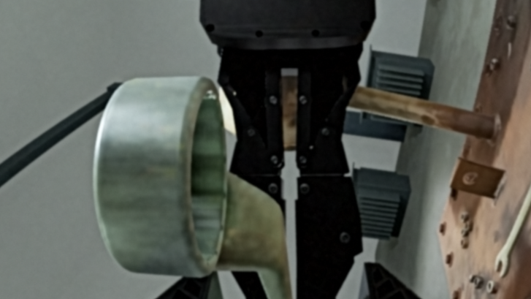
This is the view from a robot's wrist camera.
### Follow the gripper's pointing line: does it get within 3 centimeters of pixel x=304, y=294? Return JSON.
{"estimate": false}

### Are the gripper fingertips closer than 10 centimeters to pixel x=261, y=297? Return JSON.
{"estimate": true}

